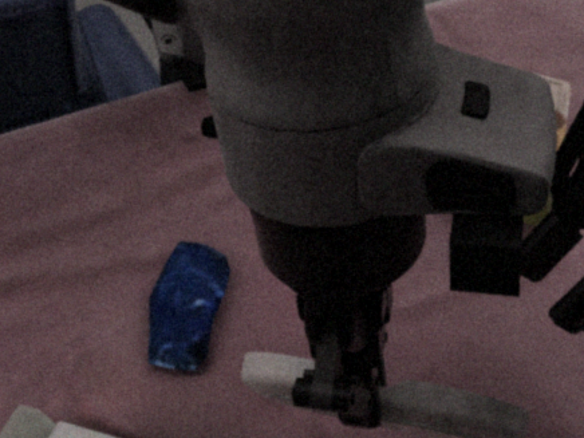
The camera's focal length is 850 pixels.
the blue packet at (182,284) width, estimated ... 53 mm
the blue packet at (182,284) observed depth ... 661 mm
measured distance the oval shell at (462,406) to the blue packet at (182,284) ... 280 mm
